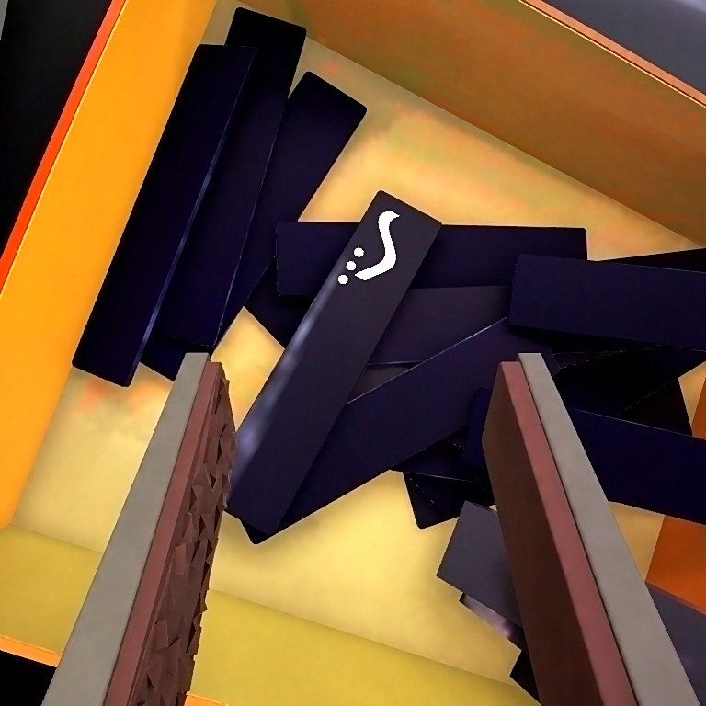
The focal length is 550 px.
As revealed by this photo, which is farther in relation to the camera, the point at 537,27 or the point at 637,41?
the point at 637,41

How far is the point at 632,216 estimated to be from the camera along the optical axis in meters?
0.20

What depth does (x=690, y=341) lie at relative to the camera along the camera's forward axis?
158mm

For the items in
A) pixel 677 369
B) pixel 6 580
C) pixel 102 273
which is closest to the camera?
pixel 6 580

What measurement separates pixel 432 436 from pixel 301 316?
54mm

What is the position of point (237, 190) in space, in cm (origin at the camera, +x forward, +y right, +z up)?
(16.7, -3.5, 4.9)

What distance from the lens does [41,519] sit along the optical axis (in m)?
0.16

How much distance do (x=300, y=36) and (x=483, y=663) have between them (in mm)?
212

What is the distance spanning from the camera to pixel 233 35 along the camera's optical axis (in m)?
0.17

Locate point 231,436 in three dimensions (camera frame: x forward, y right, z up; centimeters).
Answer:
(9.2, -2.0, -1.4)

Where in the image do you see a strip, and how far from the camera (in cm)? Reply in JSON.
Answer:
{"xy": [170, 178], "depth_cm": 16.4}

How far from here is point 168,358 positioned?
6.41 inches

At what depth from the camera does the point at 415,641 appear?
0.18 meters

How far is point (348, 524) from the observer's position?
0.582 ft

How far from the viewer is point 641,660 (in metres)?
0.05

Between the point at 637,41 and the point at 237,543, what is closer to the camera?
the point at 237,543

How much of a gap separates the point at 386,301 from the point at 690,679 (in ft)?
0.39

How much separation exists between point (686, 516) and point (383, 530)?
8.7cm
